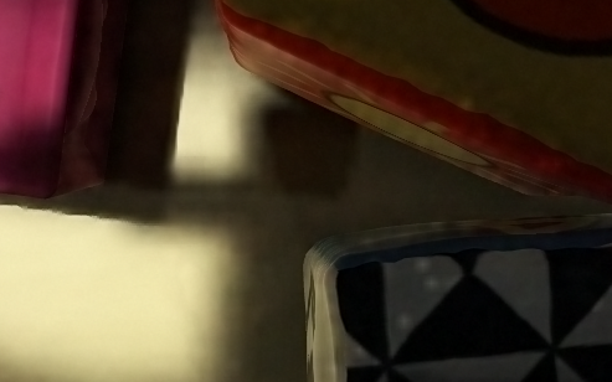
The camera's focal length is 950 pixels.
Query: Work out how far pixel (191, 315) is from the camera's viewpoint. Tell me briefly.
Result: Approximately 215 mm.
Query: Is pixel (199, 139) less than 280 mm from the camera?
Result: Yes
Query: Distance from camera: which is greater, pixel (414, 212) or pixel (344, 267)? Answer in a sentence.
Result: It's pixel (414, 212).
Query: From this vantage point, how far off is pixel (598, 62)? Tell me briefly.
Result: Estimated at 136 mm.
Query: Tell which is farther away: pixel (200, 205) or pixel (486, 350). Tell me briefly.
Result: Pixel (200, 205), I'd say.
